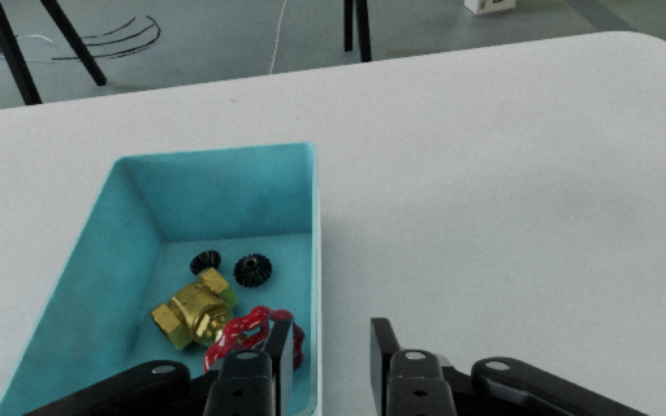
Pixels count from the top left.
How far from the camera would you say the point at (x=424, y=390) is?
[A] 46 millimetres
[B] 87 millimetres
[B]
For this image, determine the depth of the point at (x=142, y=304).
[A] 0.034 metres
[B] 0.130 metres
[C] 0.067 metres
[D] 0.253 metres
[D]
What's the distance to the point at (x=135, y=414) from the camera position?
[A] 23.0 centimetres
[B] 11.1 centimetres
[B]
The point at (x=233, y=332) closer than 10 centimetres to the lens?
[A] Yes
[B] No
[B]
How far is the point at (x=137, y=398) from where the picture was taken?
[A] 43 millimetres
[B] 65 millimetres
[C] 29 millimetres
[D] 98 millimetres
[D]
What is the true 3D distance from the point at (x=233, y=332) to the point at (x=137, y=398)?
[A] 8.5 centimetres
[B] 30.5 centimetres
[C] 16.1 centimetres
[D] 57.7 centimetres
[A]
